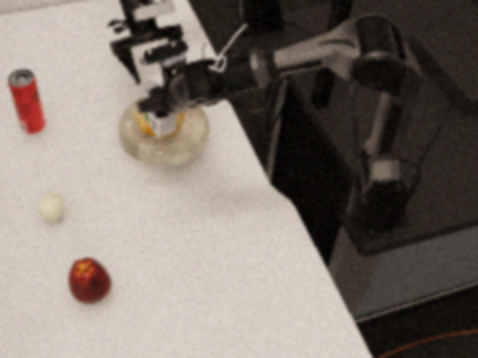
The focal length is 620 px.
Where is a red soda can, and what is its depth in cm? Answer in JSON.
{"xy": [33, 113], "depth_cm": 131.3}
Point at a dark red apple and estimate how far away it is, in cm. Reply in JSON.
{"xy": [87, 283], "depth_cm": 103.5}
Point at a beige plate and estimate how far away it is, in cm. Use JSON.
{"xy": [159, 157], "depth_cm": 128.7}
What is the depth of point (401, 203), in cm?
110.3
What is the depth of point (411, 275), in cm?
155.7
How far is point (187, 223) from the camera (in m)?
1.203
